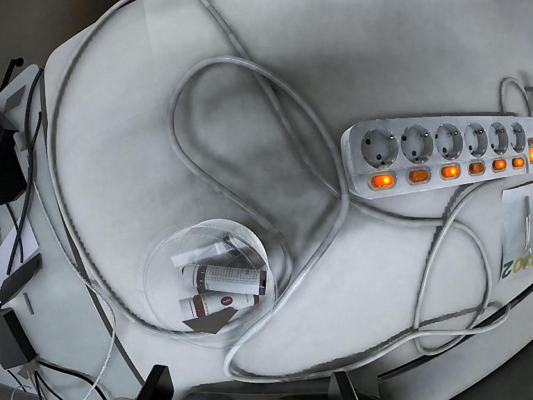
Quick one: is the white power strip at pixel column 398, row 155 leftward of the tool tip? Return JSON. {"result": false}
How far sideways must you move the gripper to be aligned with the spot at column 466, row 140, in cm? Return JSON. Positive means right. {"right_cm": 24}
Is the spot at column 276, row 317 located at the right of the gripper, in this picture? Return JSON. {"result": true}
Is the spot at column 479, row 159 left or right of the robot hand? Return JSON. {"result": "right"}
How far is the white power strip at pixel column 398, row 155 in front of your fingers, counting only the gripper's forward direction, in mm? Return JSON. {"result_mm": 112}
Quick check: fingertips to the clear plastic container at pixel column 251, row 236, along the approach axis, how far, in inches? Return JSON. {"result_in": 5}
